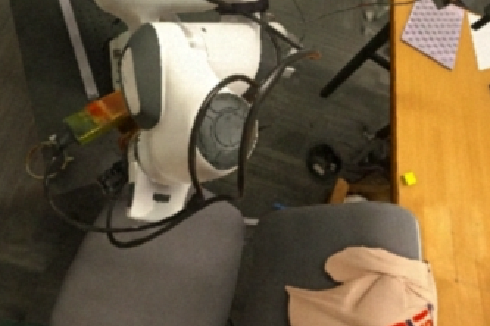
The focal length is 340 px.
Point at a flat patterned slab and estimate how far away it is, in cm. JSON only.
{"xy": [424, 19], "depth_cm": 113.6}
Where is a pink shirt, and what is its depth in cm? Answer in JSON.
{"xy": [359, 322], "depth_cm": 58.6}
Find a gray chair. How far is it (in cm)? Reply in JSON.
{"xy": [143, 312], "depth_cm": 87.9}
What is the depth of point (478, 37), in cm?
118.2
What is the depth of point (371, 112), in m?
2.083
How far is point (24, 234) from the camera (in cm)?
134.4
